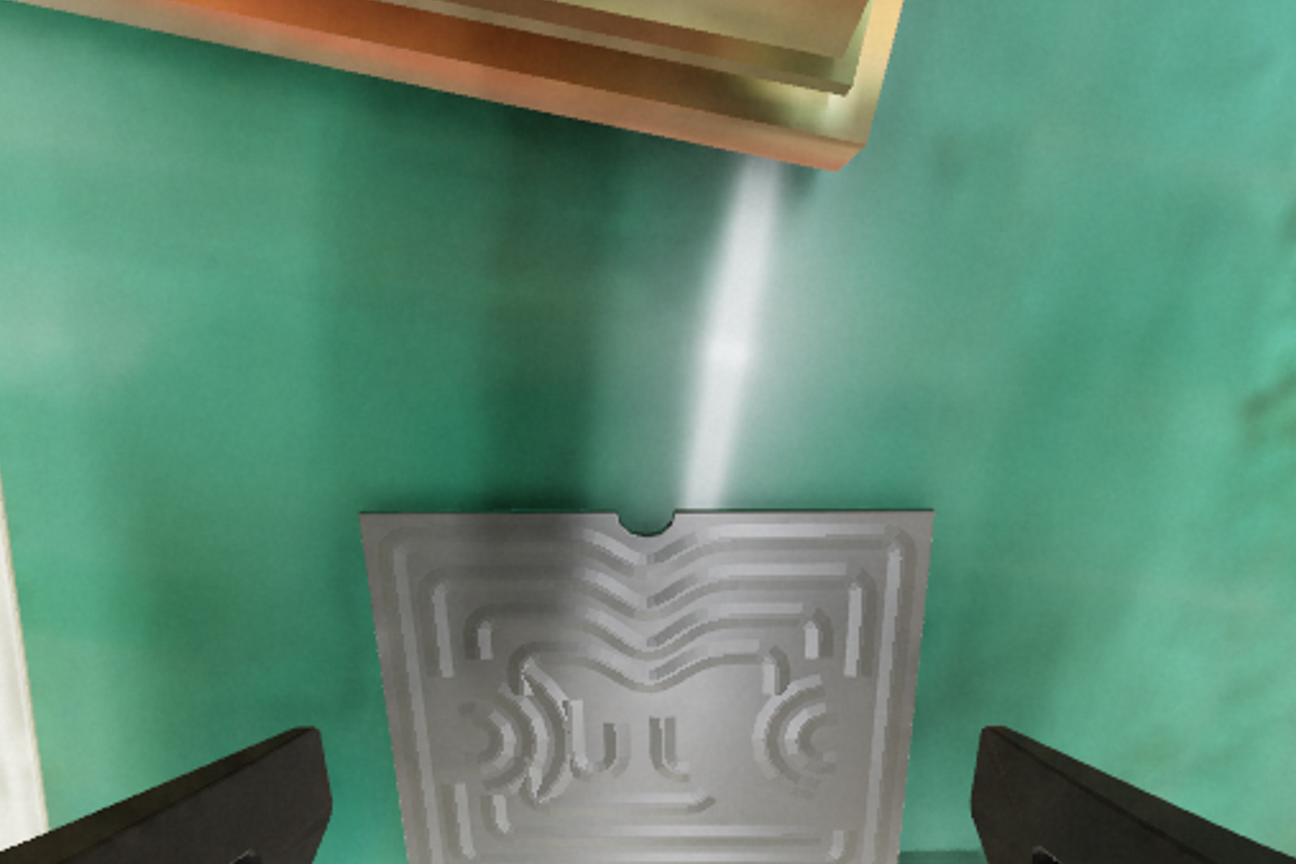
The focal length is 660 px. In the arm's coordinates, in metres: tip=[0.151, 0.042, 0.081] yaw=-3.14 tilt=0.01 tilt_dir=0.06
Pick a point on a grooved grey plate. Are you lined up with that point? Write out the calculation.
Grooved grey plate: at (694, 678)
Going straight down, the gripper lands at: (654, 714)
Offset right in the picture ≈ 0.006 m
Offset up in the picture ≈ 0.006 m
Picture right, in the arm's axes = (cos(yaw), sin(yaw)) = (cos(-3.14), sin(-3.14)) = (-1.000, -0.002)
Picture up, in the arm's axes = (-sin(yaw), cos(yaw)) = (0.002, -1.000)
Move = offset right × picture right + offset up × picture up = 0.006 × (-1.000, -0.002) + 0.006 × (0.002, -1.000) = (-0.006, -0.006) m
Goal = tip + move = (0.151, 0.042) + (-0.006, -0.006) = (0.145, 0.036) m
Distance to move = √((-0.006)² + (-0.006)²) = 0.008 m
Lined up (within 0.02 m)? 0.008 < 0.02, so yes
